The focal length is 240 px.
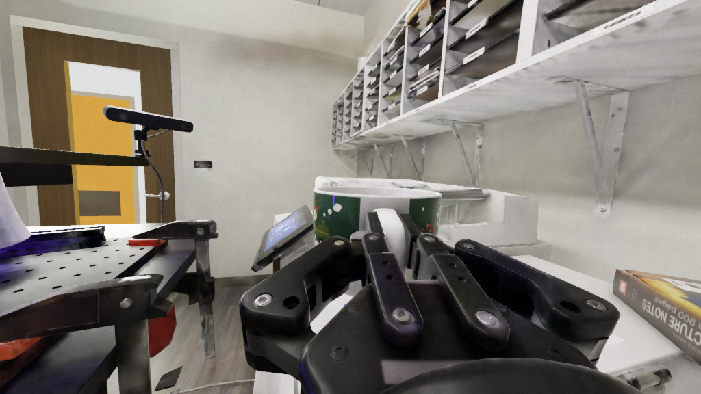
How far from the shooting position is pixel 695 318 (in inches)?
9.60

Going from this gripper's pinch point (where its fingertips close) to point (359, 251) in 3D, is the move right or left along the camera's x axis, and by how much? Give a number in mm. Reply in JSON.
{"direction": "left", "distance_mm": 21}

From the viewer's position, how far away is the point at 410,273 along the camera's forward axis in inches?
7.34

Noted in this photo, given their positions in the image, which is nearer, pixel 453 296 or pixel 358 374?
pixel 358 374

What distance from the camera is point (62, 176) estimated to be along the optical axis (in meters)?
0.591

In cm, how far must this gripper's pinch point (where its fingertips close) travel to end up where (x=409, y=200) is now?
2.5

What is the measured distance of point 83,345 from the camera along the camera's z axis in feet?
0.564

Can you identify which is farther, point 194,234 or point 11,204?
point 194,234

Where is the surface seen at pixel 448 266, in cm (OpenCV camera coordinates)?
(3.9, 2.8, 9.5)

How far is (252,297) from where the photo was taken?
81mm

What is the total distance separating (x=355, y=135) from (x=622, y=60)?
1203mm

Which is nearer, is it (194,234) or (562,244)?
(194,234)

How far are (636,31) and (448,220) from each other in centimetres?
51.7

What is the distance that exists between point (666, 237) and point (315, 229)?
0.721m

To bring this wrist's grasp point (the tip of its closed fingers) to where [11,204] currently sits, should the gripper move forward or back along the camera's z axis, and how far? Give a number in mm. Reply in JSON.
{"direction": "forward", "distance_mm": 69}

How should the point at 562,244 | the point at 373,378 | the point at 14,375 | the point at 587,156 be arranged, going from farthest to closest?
the point at 562,244, the point at 587,156, the point at 14,375, the point at 373,378

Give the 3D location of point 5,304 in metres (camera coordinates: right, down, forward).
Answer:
(-0.280, 0.088, 0.194)

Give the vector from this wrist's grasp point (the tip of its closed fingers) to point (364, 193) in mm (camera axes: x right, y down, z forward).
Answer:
(-9, -25, 115)

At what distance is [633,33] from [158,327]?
2.638 feet

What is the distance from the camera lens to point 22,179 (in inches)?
19.10

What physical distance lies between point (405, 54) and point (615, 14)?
59.4cm

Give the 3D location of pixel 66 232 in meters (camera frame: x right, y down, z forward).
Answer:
(-0.363, 0.046, 0.305)

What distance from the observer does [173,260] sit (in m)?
0.322

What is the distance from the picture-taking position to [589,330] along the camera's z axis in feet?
0.257

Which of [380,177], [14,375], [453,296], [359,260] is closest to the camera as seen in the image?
[453,296]

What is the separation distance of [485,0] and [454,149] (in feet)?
1.960

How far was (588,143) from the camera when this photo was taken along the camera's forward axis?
540 mm
